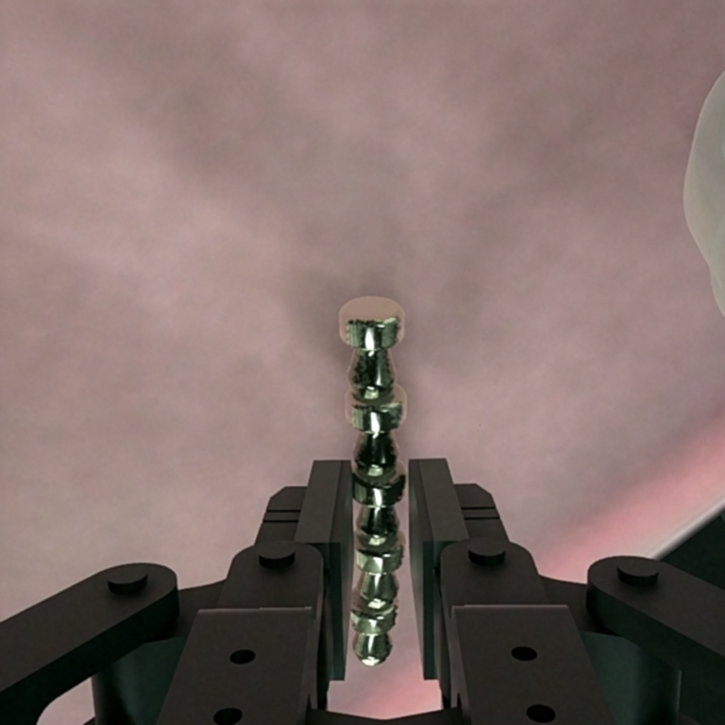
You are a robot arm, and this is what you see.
Please tell me the depth of pixel (206, 623) as seen from the camera. No need to be exact. Tell me briefly.
Answer: Relative to the camera, pixel (206, 623) sits at a depth of 0.09 m.
depth of pixel (673, 609)
No need to be exact. Tell me briefly.
Answer: Pixel (673, 609) has a depth from the camera of 0.10 m.
Any idea how far pixel (95, 659) is from pixel (502, 603)? No need to be exact. Tell me briefly.
Answer: Measured point to point, pixel (95, 659) and pixel (502, 603) are 0.05 m apart.
What's the camera's distance to pixel (95, 659)? No need to be exact. Tell me briefly.
Answer: The camera sees pixel (95, 659) at a depth of 0.10 m.
